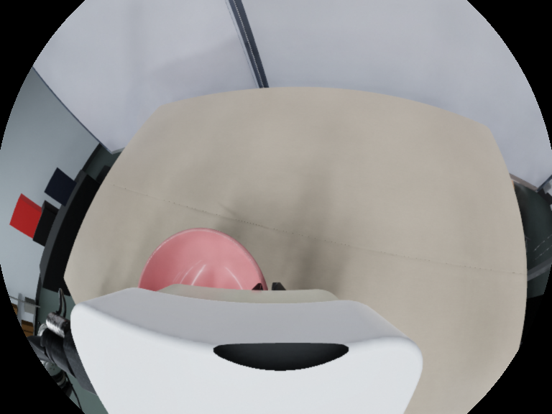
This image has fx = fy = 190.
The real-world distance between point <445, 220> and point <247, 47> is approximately seventy-two centimetres.
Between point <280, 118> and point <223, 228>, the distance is twenty-seven centimetres.
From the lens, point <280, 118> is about forty centimetres away.
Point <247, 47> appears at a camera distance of fifty centimetres.
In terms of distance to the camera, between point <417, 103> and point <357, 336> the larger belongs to point <417, 103>.
